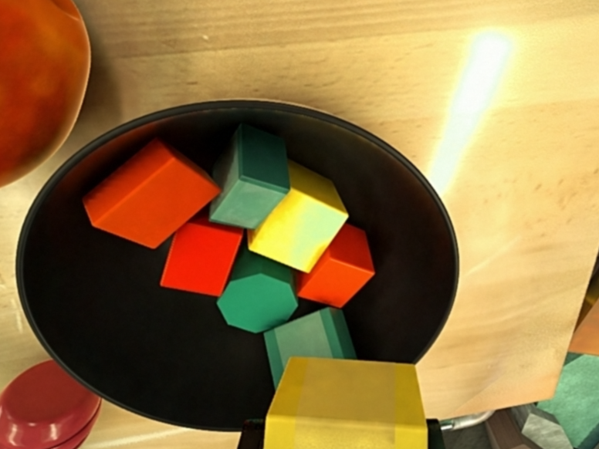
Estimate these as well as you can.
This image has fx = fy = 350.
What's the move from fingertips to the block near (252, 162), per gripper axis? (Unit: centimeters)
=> 3.8 left, then 5.5 up, then 7.1 forward
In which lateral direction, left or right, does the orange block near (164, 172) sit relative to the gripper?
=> left
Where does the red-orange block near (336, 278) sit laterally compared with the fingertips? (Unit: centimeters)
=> 0.5 left
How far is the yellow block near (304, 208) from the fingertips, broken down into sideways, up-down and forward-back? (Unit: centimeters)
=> 1.9 left, then 2.9 up, then 7.7 forward
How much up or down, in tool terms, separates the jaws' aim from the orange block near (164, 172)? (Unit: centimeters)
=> 5.8 up
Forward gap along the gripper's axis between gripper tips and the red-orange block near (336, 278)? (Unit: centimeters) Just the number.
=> 7.4
